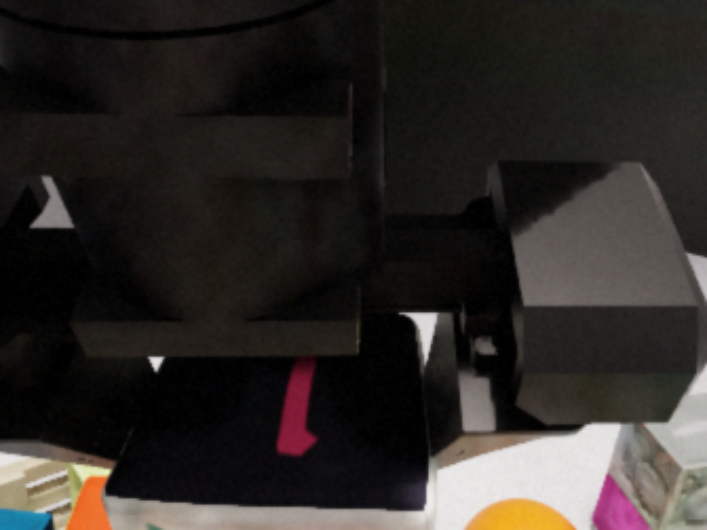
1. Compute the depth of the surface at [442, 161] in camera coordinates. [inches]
55.4
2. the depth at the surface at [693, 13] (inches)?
38.9
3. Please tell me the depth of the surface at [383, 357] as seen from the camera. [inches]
7.9
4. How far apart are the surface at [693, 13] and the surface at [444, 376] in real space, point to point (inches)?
41.2
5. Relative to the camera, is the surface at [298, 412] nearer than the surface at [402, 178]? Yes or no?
Yes.
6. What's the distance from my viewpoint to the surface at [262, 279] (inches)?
4.4
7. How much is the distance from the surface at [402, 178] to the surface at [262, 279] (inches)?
55.4
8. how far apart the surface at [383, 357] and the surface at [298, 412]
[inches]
1.2
